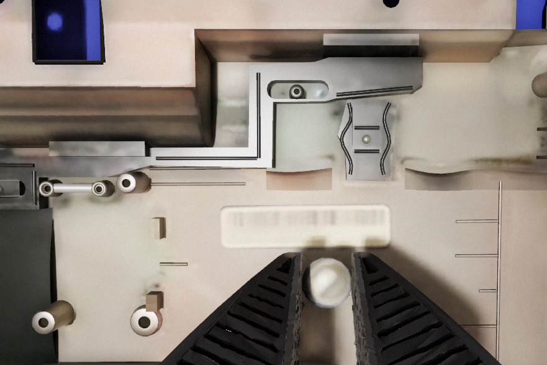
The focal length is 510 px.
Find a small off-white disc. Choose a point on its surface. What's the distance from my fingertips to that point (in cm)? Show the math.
Where the fingertips would meet: pixel (326, 261), depth ≈ 11.9 cm
Small off-white disc: pixel (326, 282), depth ≈ 11.8 cm
Forward = object depth - fingertip depth = 11.8 - 11.9 = -0.1 cm
Right of the fingertips ≈ 0.0 cm
Down from the fingertips ≈ 0.5 cm
Total distance = √(forward² + right² + down²) = √((-0.1)² + 0.0² + 0.5²) = 0.5 cm
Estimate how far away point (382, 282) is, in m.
0.104
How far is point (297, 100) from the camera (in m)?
0.150
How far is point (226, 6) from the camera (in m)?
0.134
